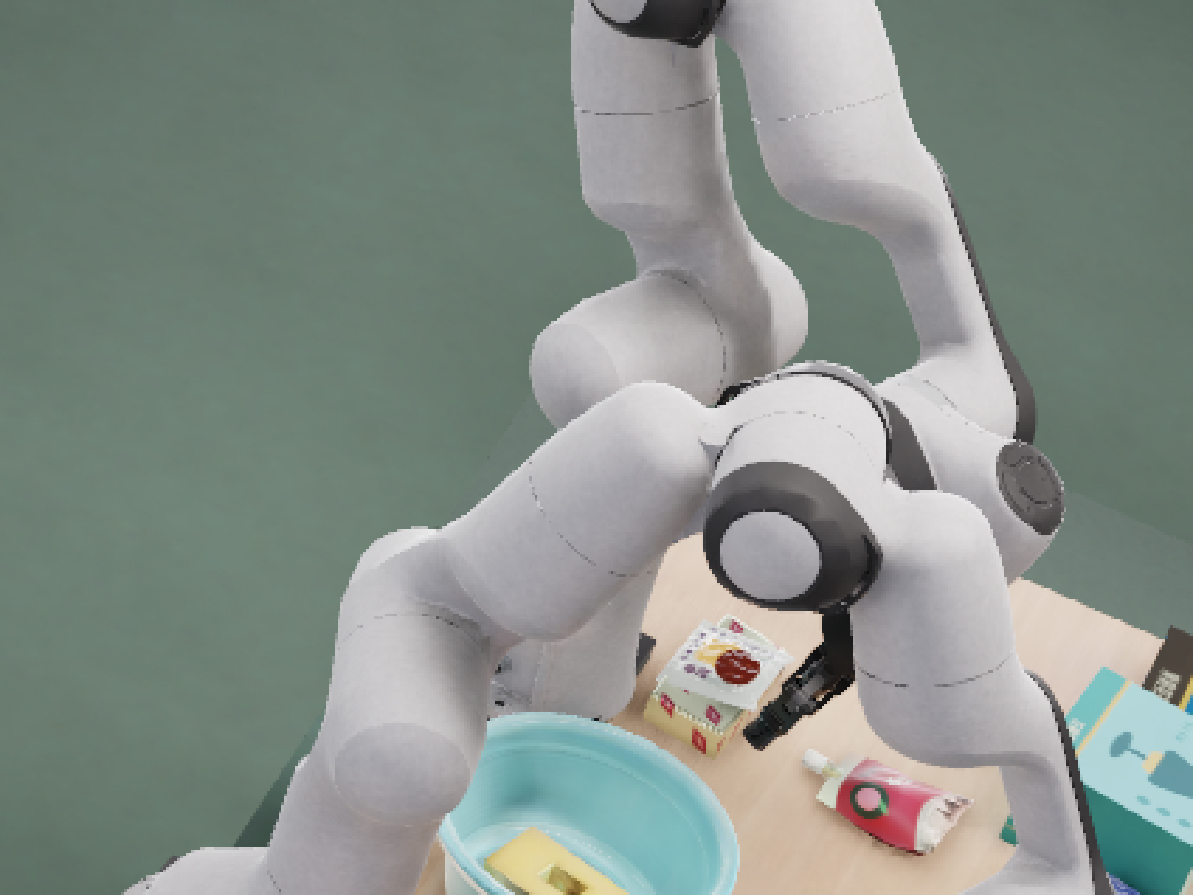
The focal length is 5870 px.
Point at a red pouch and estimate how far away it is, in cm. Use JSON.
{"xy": [935, 811], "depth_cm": 468.4}
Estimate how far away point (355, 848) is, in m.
4.112
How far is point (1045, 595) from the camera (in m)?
4.988
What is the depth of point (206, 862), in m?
4.260
